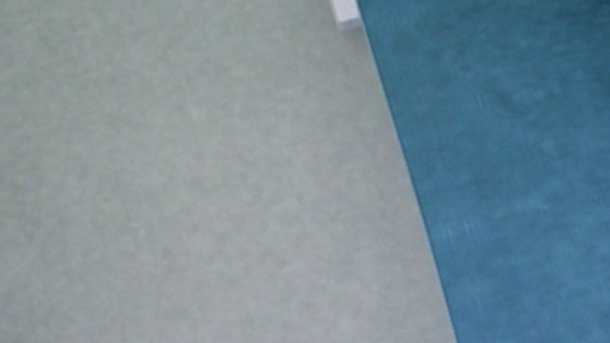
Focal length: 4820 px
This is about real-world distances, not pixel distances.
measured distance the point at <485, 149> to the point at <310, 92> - 0.87 m.
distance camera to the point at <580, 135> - 4.41 m.
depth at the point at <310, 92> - 5.26 m.
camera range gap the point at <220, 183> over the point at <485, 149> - 0.81 m.
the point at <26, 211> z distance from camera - 5.21 m.
